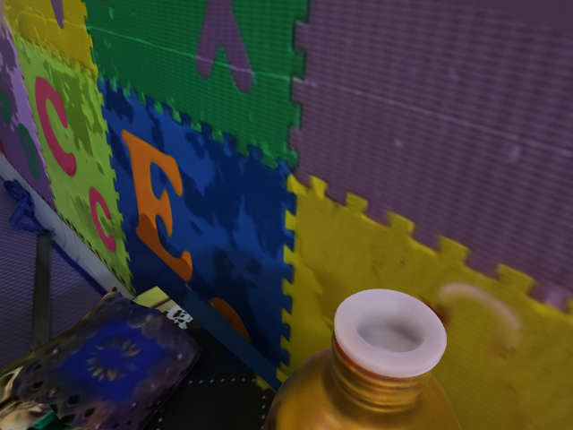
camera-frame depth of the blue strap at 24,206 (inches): 39.2
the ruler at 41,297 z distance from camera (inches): 30.1
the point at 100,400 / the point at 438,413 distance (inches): 9.4
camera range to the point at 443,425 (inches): 5.6
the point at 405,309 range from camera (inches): 5.6
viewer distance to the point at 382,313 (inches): 5.7
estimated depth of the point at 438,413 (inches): 5.6
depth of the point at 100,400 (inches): 11.6
